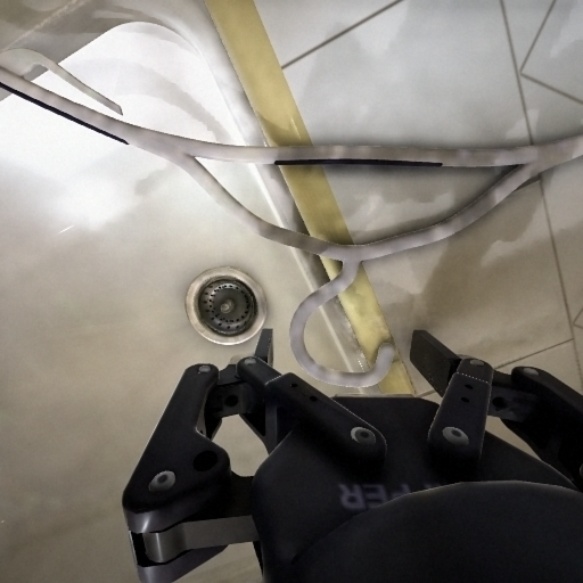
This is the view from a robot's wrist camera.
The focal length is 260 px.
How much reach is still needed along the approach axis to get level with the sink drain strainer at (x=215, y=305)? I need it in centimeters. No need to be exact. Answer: 20 centimeters
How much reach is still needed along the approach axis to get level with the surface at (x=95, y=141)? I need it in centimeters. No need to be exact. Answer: 10 centimeters
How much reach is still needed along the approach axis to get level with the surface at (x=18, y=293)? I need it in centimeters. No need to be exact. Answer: 17 centimeters
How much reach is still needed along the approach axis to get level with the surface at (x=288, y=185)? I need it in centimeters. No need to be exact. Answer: 1 centimeter
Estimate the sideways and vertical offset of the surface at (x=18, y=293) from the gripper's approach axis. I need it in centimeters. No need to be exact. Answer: left: 40 centimeters, then down: 2 centimeters
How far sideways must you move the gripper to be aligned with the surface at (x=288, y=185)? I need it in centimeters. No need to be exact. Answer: left: 3 centimeters
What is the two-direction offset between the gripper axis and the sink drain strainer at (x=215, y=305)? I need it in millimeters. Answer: left: 142 millimeters, then down: 46 millimeters
